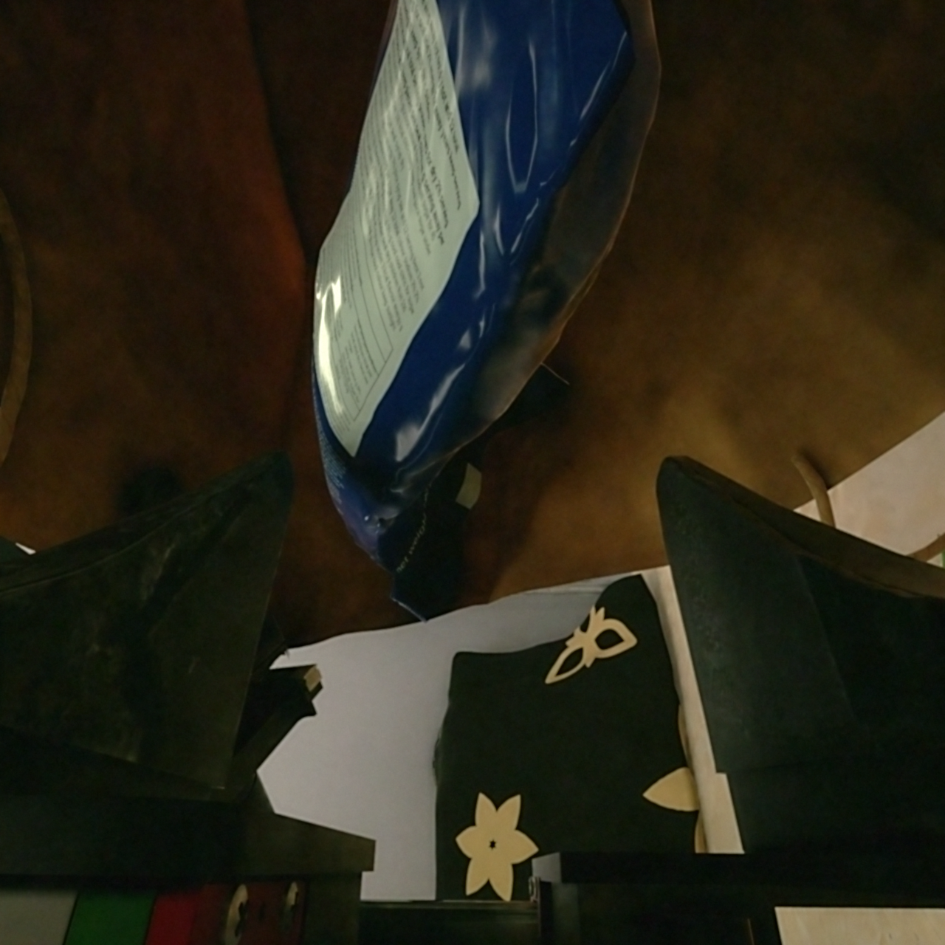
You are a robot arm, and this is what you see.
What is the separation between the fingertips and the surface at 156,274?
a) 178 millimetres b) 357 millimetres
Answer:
a) 178 millimetres
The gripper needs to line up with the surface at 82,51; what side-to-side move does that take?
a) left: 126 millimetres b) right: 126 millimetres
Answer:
a) left: 126 millimetres
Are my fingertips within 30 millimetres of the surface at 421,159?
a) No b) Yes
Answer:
a) No
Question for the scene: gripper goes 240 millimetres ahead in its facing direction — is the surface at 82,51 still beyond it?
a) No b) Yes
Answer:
a) No
